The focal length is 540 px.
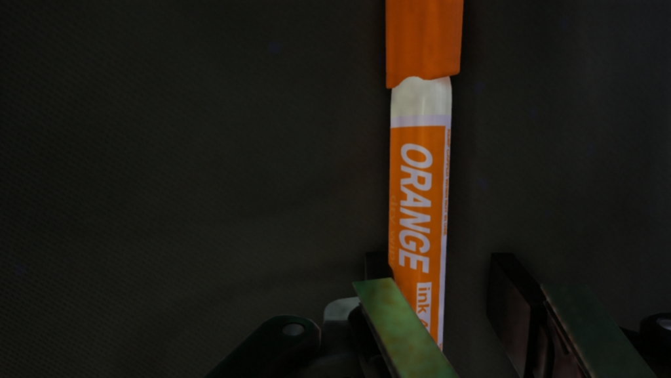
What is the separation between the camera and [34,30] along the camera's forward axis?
14.1 centimetres

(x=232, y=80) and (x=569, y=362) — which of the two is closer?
(x=569, y=362)

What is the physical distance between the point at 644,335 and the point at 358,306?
2.48 inches

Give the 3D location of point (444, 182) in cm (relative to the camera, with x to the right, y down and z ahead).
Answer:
(2.9, -0.2, 14.3)

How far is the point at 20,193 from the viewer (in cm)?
15.8

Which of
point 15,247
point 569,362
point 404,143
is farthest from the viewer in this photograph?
point 15,247

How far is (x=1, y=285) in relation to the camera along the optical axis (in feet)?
0.553

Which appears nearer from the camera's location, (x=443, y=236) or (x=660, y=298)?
(x=443, y=236)

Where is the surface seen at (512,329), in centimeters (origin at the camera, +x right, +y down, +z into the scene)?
(4.8, 3.8, 14.5)

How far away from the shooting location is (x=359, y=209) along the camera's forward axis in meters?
0.162

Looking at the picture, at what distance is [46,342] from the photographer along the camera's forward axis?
0.575 ft

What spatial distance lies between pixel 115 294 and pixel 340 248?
74mm

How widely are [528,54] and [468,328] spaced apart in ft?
0.280

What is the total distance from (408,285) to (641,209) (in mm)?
75

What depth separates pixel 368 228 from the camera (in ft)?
0.539

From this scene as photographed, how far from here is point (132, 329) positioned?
175mm

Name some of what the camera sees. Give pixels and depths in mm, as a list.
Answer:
- orange marker (413,272): 148 mm

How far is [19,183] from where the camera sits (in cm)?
15.7
